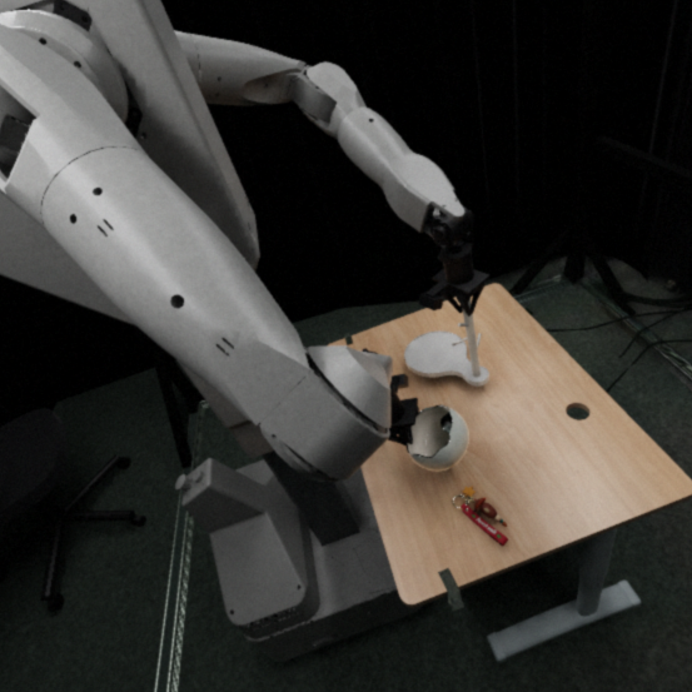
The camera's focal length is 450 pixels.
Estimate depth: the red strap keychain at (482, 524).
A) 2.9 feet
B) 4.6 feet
A)
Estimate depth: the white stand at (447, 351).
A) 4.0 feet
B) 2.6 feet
A)
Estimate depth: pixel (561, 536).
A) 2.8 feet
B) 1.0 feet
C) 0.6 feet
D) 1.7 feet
A)
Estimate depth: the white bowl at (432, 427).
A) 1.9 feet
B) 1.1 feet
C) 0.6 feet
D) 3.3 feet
D)
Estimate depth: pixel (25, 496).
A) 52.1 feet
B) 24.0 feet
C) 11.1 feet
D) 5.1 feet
D)
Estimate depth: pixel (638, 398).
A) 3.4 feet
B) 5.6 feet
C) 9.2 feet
B)
